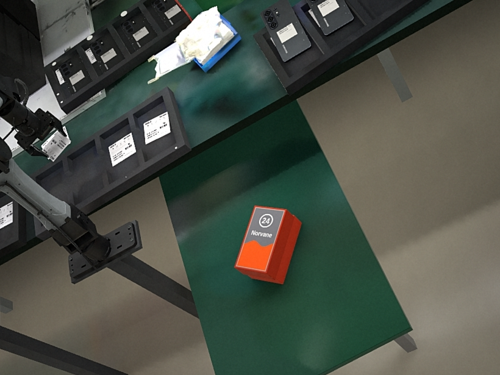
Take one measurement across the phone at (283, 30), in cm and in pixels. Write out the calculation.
True size ≈ 7.9 cm
Edges: (271, 37), (299, 22)
Apparent size = √((299 - 271)² + (37 - 22)²) = 32 px
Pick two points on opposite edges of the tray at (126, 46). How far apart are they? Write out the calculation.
True size ≈ 38.8 cm
Edges: (53, 92), (160, 17)
Apparent size = √((160 - 53)² + (92 - 17)²) = 131 px
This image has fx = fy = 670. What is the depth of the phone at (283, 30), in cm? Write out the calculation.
Distance = focal length · true size / apparent size = 670 · 7.9 / 32 = 165.4 cm
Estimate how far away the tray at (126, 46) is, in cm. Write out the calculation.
Distance = focal length · true size / apparent size = 670 · 38.8 / 131 = 198.4 cm
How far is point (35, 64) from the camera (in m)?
2.084
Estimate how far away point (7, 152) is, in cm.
140.7
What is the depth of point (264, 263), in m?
1.555
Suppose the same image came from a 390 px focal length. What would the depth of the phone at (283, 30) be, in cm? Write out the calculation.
Distance = focal length · true size / apparent size = 390 · 7.9 / 32 = 96.3 cm
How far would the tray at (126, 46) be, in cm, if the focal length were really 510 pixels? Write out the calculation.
Distance = focal length · true size / apparent size = 510 · 38.8 / 131 = 151.1 cm
